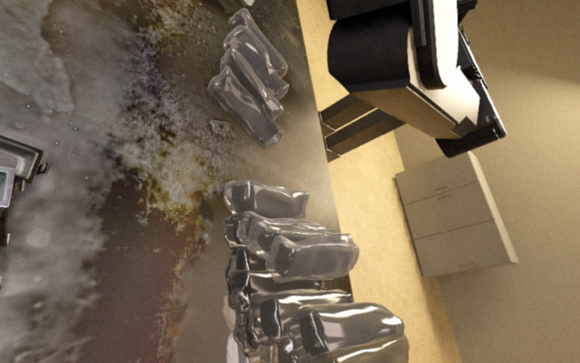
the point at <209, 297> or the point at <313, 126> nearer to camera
point at <209, 297>
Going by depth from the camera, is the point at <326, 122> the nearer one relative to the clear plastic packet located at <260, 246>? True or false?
false
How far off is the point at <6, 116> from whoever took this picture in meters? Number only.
0.292
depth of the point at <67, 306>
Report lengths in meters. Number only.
0.275
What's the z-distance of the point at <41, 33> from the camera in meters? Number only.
0.342
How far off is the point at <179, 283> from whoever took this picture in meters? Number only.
0.357
